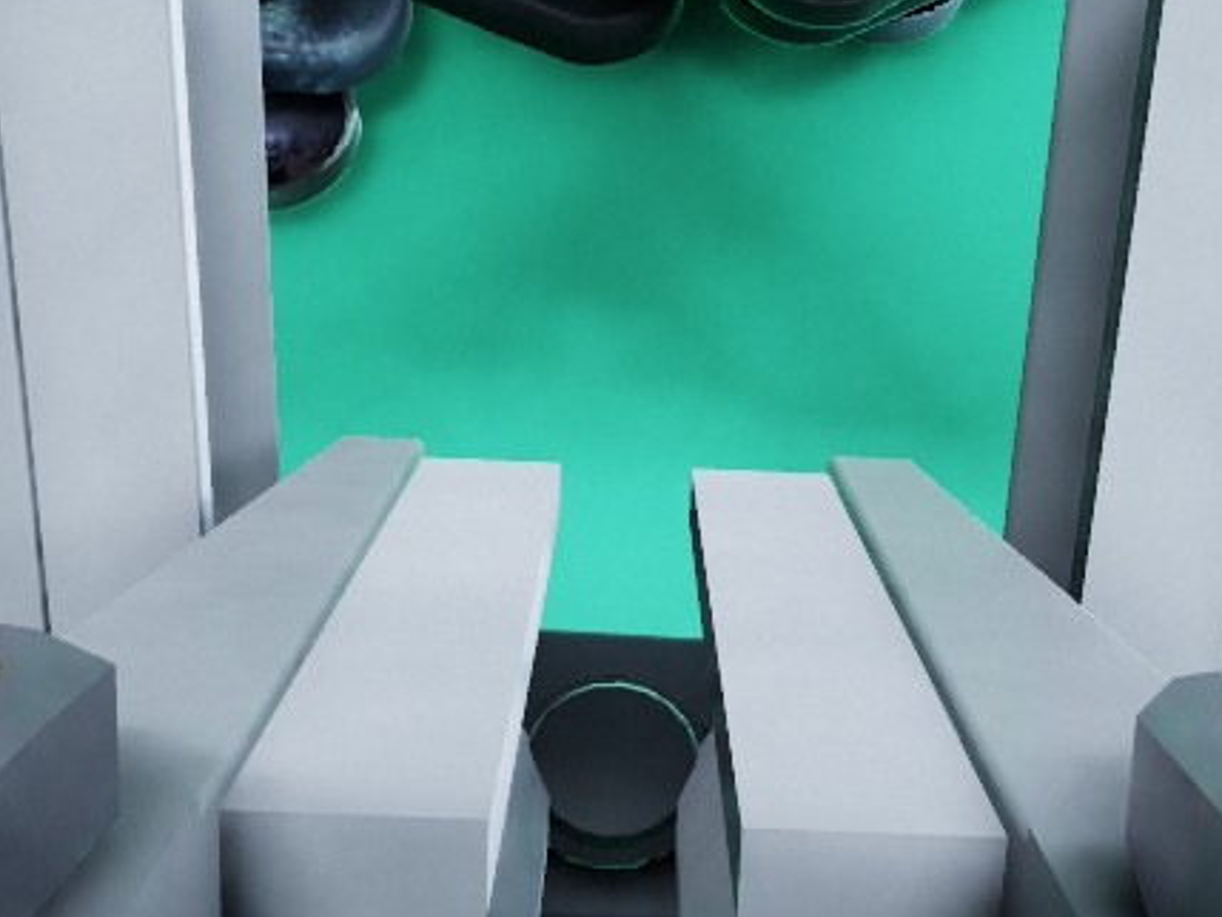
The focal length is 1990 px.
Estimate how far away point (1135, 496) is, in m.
0.094
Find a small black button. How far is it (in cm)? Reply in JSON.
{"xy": [642, 739], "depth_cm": 11.2}
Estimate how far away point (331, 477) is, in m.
0.097
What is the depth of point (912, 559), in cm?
8.5
